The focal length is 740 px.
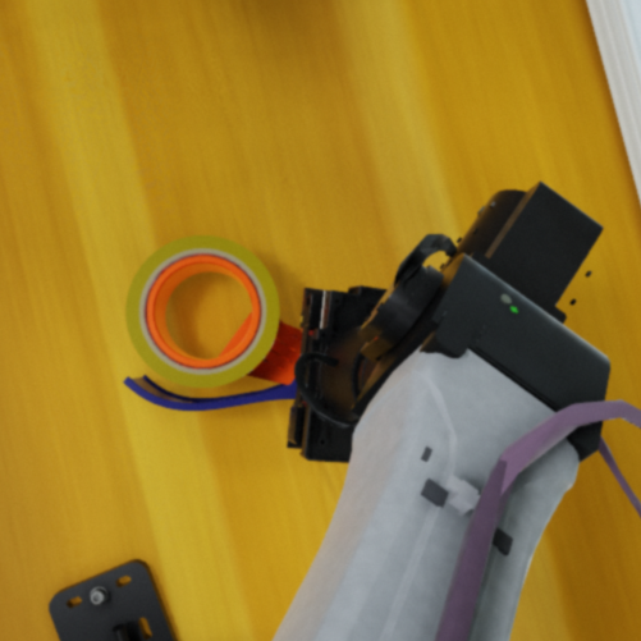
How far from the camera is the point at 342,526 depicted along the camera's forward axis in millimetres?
208

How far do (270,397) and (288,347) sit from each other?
0.07 metres

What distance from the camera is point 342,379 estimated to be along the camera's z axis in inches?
15.24

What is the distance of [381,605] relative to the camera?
0.558ft

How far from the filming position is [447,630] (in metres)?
0.16

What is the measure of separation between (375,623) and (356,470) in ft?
0.23

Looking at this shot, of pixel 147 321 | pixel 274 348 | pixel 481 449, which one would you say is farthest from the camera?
pixel 274 348

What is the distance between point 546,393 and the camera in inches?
9.42

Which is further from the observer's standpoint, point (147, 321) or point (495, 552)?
point (147, 321)

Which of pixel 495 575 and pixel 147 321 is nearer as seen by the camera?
pixel 495 575

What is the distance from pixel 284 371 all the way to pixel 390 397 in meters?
0.29

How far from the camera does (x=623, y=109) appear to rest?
1.459ft

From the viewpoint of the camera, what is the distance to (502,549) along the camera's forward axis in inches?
7.59

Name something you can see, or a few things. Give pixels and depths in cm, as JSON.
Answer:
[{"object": "yellow tape roll", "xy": [146, 274], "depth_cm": 47.9}]

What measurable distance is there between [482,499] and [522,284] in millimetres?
158

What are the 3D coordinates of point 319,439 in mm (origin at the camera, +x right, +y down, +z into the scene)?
(-1, 67, 417)

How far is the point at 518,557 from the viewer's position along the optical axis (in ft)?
0.65

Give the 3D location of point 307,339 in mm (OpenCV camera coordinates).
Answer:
(-7, 11, 430)
